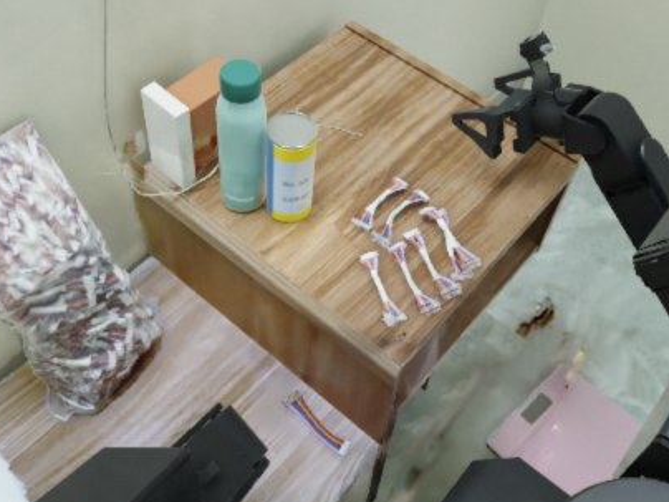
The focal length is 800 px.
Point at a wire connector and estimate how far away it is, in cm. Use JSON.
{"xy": [449, 290], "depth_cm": 94.3}
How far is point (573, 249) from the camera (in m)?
2.080
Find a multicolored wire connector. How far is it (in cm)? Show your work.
Pixel: (338, 448)
Edge pixels: (289, 396), (345, 453)
Size in the image = sqrt((345 - 289)^2 + (453 - 396)^2) = 80 px
Physical size ≈ 10.7 cm
Depth = focal length * physical size / size in the image = 800 * 10.7 / 80 = 107.0 cm
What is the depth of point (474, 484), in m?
1.411
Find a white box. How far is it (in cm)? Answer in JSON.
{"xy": [171, 154], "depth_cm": 98.1}
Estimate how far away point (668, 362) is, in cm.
189.0
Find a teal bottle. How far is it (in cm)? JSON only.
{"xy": [239, 144], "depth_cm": 90.7}
